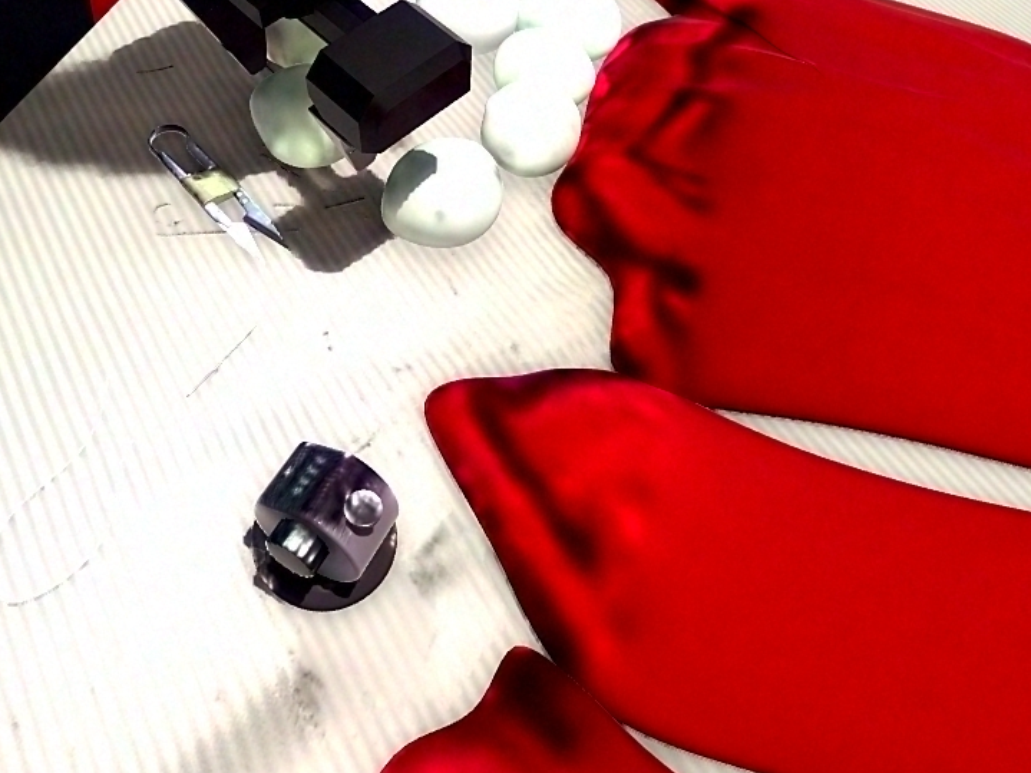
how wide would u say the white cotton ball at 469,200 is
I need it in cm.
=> 5.9
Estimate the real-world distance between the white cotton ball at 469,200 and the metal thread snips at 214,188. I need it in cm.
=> 13.0
